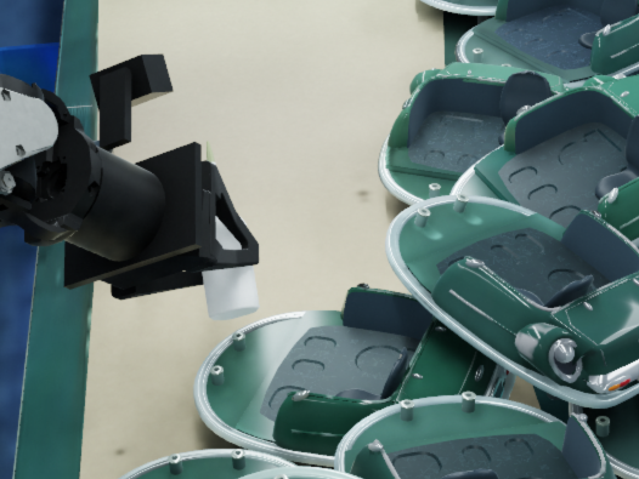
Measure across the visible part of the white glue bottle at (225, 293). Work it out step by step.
Real size ≈ 3.3 cm
Edge pixels: (205, 297), (256, 289)
Size in the image = sqrt((256 - 205)^2 + (297 - 289)^2) = 52 px
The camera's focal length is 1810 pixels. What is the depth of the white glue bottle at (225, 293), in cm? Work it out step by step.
Distance from the camera = focal length * real size / size in the image = 1810 * 3.3 / 52 = 114.9 cm
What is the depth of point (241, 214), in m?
1.35
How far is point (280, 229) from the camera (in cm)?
132.9
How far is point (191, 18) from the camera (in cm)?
163.7
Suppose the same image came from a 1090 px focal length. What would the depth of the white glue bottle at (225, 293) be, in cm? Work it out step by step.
Distance from the camera = focal length * real size / size in the image = 1090 * 3.3 / 52 = 69.2 cm
